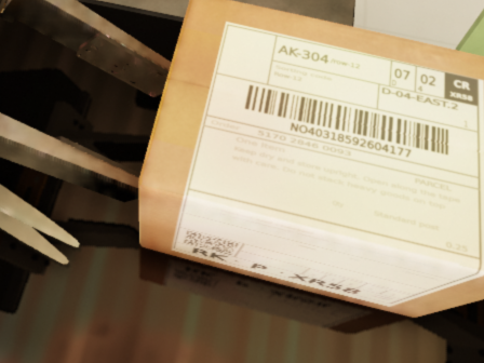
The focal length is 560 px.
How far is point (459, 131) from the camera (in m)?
0.204
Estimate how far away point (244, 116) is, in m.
0.202
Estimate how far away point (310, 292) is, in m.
0.262
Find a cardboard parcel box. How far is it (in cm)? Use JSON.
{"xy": [224, 180], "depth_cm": 19.1}
